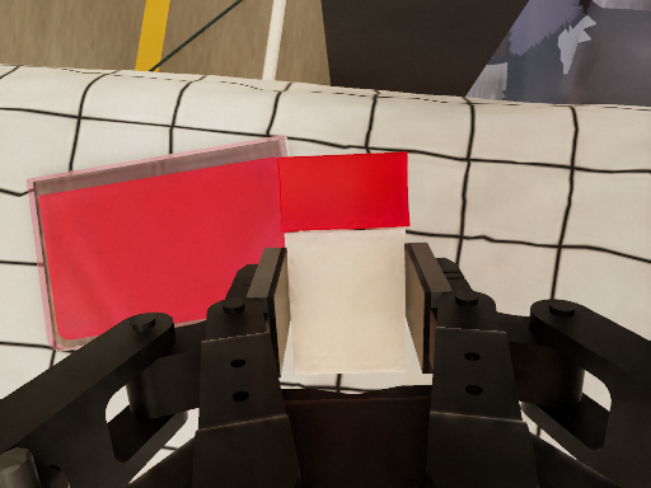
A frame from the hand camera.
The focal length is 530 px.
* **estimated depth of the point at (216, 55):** 1.022 m
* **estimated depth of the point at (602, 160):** 0.241 m
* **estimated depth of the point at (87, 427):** 0.090 m
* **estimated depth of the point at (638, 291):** 0.241 m
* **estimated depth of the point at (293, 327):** 0.155 m
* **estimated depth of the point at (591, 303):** 0.242 m
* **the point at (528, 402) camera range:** 0.110 m
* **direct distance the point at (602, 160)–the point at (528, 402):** 0.171 m
